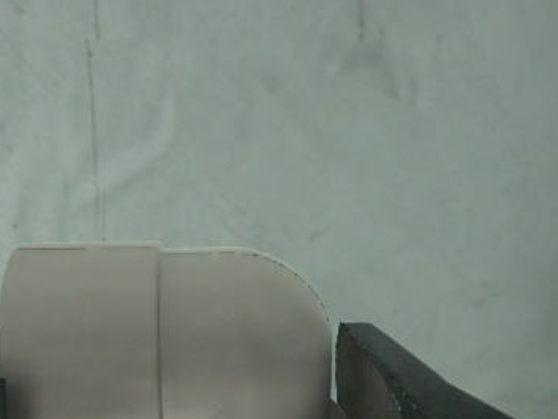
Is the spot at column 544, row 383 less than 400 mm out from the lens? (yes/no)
yes
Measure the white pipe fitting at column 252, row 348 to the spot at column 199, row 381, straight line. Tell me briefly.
Looks like 8 mm.
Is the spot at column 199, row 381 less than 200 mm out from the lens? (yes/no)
yes
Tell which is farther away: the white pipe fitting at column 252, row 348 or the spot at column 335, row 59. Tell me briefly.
The spot at column 335, row 59 is further.
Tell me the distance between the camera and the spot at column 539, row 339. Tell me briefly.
It's about 241 mm away.
